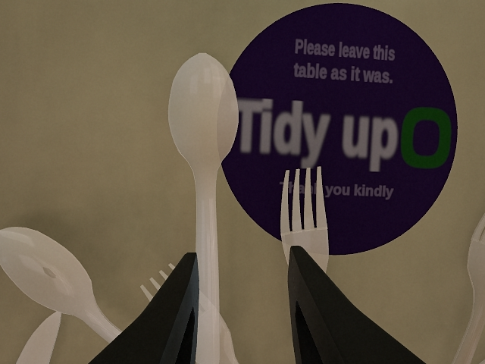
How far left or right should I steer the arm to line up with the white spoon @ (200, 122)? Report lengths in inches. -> left by 0.7 in
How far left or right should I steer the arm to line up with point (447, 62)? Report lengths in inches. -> right by 4.1 in
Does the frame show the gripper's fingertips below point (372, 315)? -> no
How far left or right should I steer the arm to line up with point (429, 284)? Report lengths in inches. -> right by 3.8 in
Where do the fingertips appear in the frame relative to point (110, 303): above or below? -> above
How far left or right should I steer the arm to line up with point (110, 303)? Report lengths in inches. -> left by 2.4 in
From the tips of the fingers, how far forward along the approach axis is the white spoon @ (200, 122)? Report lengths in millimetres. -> 86 mm
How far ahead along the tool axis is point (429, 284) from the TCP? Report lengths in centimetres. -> 5.7 cm
